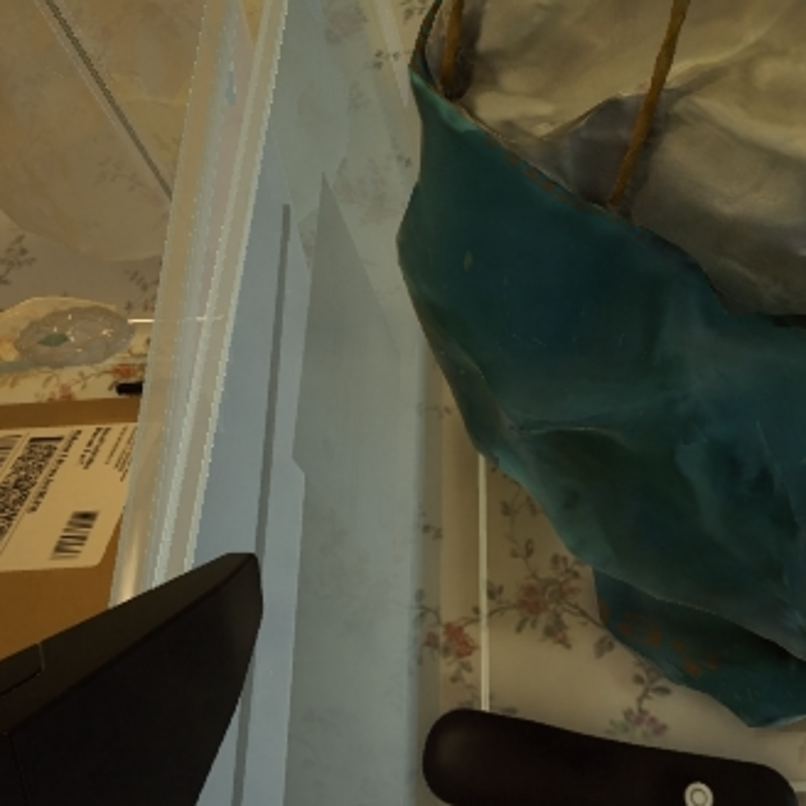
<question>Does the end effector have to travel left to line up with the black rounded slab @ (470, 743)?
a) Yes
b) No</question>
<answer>a</answer>
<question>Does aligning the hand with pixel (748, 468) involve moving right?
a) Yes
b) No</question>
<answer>a</answer>
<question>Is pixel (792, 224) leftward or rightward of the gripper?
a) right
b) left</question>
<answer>a</answer>
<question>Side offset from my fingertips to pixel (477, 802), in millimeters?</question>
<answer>11 mm to the left</answer>
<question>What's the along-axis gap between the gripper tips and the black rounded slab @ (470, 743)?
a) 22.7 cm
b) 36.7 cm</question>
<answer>a</answer>
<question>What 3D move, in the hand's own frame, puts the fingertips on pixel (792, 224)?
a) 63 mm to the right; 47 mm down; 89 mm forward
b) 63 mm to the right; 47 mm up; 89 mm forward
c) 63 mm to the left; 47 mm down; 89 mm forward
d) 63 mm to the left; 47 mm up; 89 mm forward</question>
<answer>b</answer>
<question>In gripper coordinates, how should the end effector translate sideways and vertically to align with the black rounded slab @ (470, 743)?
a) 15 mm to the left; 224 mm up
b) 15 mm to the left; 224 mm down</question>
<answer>b</answer>
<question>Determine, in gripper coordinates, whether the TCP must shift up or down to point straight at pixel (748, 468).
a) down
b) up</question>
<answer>a</answer>
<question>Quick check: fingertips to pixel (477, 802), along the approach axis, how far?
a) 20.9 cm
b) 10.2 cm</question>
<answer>a</answer>
